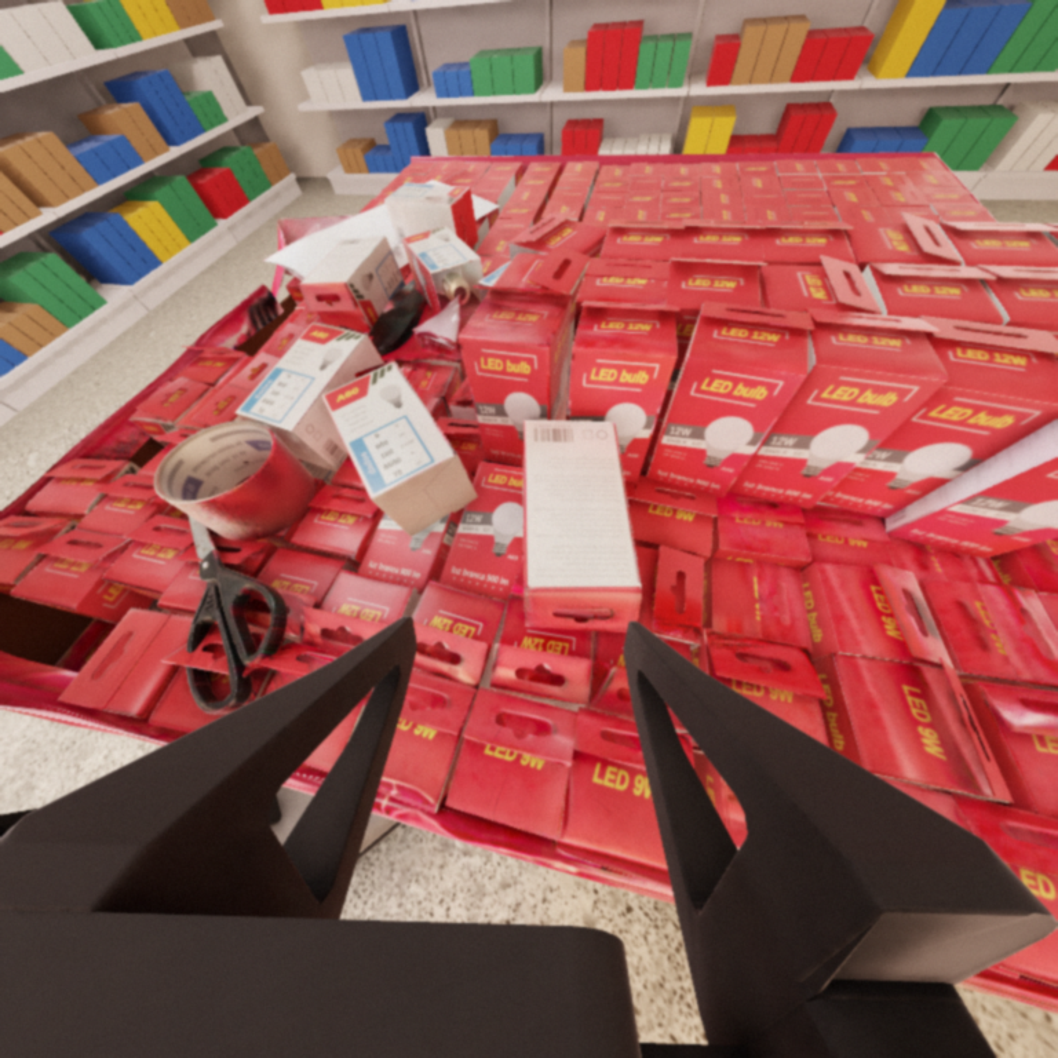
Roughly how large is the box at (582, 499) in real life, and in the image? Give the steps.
True size: about 12.2 cm
Edges: (582, 421), (582, 629)
Size in the image = 629 - 421 = 208 px
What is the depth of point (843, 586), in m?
0.218
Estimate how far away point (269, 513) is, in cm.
25.1
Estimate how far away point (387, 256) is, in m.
0.414
